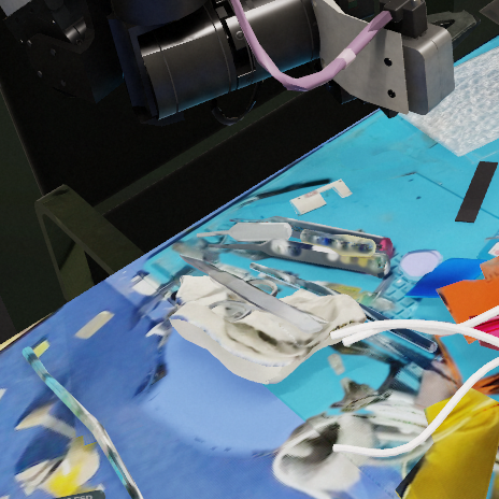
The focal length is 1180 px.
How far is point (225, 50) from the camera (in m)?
0.650
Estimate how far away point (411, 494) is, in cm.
58.4
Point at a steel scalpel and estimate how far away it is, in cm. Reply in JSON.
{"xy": [239, 283], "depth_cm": 73.7}
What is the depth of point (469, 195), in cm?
75.9
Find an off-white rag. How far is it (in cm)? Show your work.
Pixel: (279, 355)
Opposite edges: (170, 321), (335, 343)
Span in the image = √((335 − 170)² + (343 − 321)²) = 166 px
Real span ≈ 9.8 cm
Depth = focal length × real span ÷ span in the image = 1180 × 9.8 ÷ 166 = 69.7 cm
